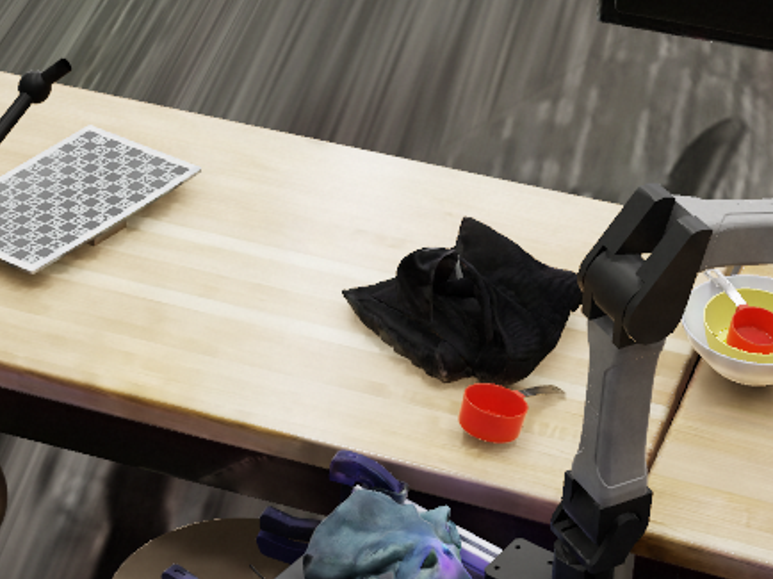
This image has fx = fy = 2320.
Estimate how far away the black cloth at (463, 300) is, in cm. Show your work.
Actual span ≈ 20.3 cm
Edge pixels: (399, 262), (549, 352)
Span in pixels = √((549 - 399)² + (352 - 262)²) = 175 px
Distance from the camera = focal length · actual span / span in pixels = 2320 · 20.3 / 175 = 269.1 cm
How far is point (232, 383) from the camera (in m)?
2.638
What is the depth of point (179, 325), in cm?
273.0
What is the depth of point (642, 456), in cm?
226.7
